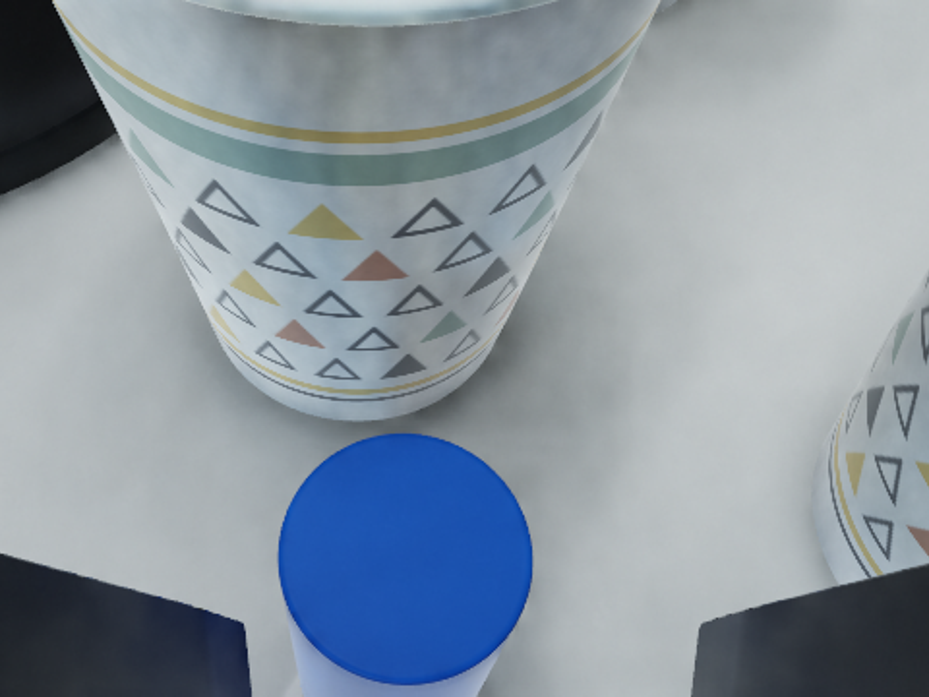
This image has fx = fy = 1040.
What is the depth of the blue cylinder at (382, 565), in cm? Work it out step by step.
Real size ~ 2.9 cm
Opposite edges: (278, 565), (532, 565)
Apparent size = 532 - 278 = 254 px
Depth = focal length * real size / apparent size = 1040 * 2.9 / 254 = 11.9 cm
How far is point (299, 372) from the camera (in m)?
0.172
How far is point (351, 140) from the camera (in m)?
0.107
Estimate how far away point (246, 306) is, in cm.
15.5
